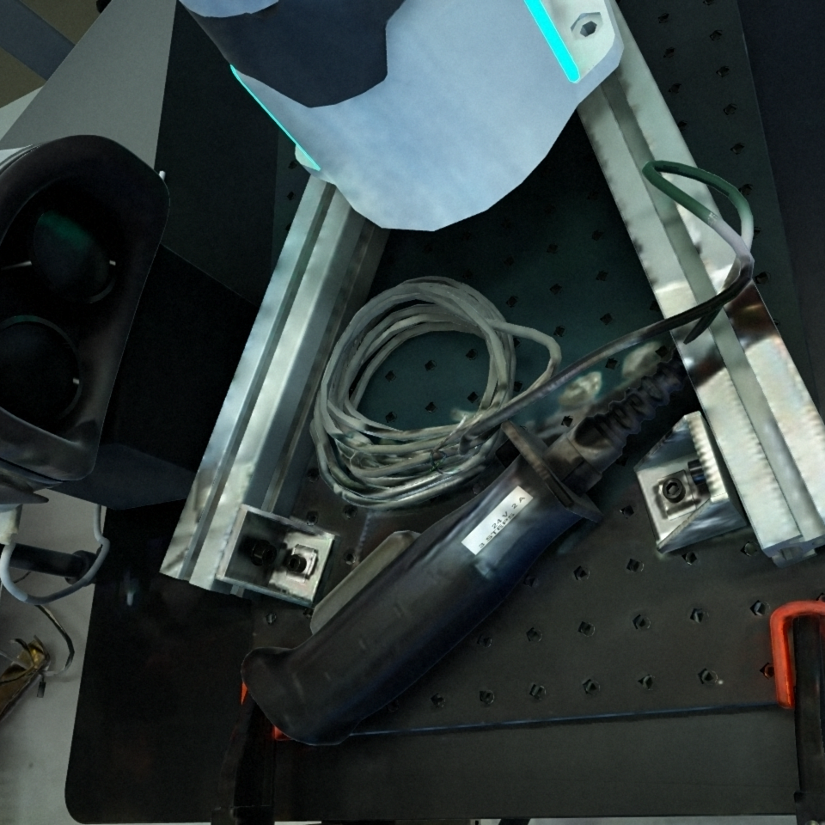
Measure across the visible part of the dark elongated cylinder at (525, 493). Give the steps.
True size ≈ 24.5 cm
Opposite edges: (268, 718), (681, 358)
Size in pixels = √((681 − 268)² + (718 − 358)²) = 548 px
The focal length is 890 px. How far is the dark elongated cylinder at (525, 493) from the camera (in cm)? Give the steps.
Depth = focal length × true size / size in pixels = 890 × 24.5 / 548 = 39.8 cm
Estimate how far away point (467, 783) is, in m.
0.413
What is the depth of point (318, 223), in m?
0.521
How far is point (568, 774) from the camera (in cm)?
39.3
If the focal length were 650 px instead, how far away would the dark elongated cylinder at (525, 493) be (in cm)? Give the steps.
Depth = focal length × true size / size in pixels = 650 × 24.5 / 548 = 29.1 cm
